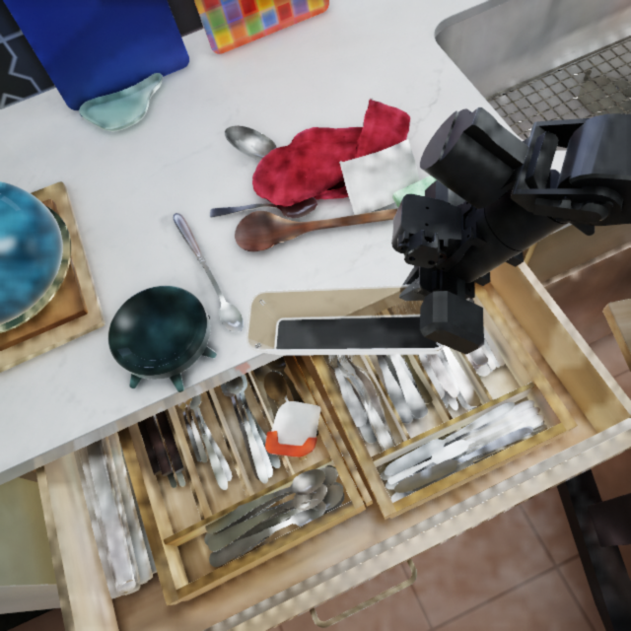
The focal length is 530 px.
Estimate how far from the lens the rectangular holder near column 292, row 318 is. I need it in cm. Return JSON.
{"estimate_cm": 68.2}
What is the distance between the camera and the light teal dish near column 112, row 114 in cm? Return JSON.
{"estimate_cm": 90.6}
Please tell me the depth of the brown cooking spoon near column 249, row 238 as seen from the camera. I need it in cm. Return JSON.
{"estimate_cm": 75.8}
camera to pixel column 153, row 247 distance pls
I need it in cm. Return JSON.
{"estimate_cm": 78.0}
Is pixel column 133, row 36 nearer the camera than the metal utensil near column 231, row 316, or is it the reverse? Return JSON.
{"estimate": "metal utensil near column 231, row 316"}
